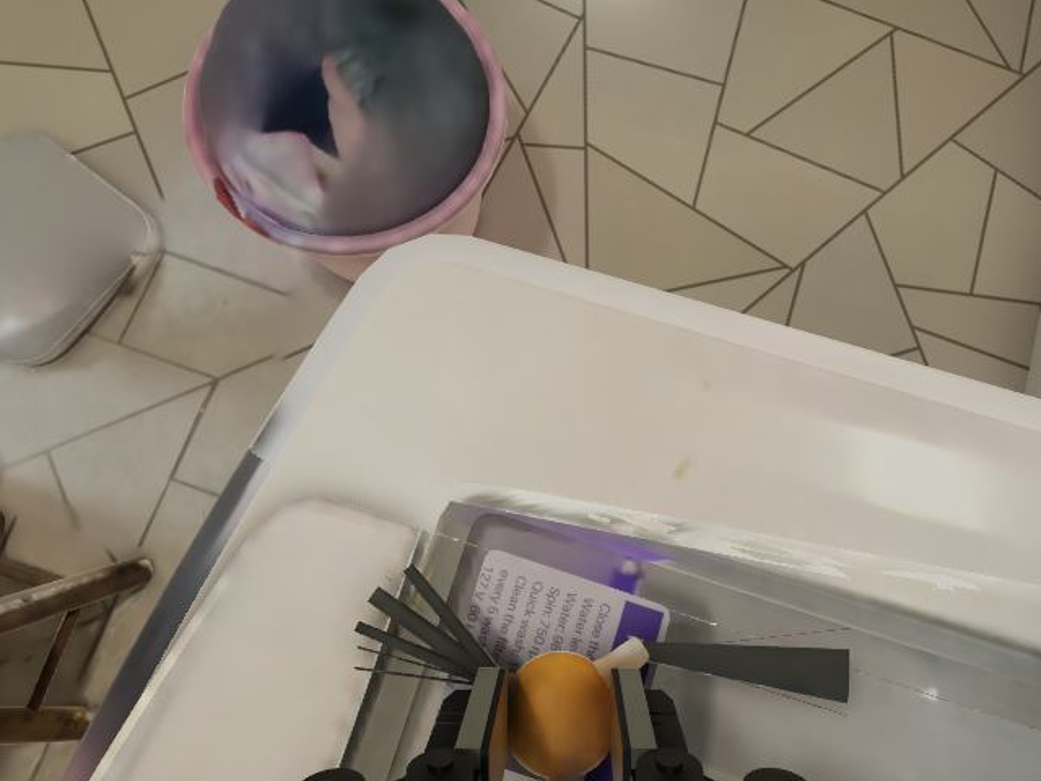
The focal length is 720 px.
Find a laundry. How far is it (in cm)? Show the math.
Location: (329, 129)
Endpoints: (198, 100), (489, 100)
Size in the image = 489 - 198 = 291 px
Real size ≈ 33.2 cm
Distance from the camera = focal length · real size / size in the image = 720 · 33.2 / 291 = 82.1 cm
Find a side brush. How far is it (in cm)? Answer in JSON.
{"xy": [540, 739], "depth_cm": 17.0}
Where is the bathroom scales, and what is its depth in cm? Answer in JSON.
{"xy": [46, 246], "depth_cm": 109.5}
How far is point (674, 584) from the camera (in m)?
0.242
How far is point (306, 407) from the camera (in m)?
0.222
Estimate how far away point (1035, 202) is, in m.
1.258
